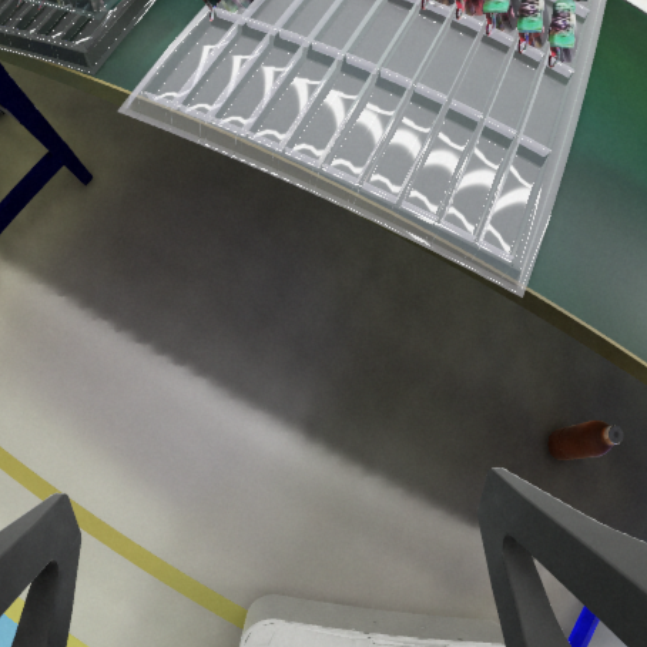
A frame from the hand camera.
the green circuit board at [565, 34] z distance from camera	387 mm
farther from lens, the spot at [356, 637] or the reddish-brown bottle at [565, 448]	The reddish-brown bottle at [565, 448]
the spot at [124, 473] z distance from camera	989 mm
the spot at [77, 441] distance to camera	997 mm
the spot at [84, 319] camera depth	1067 mm
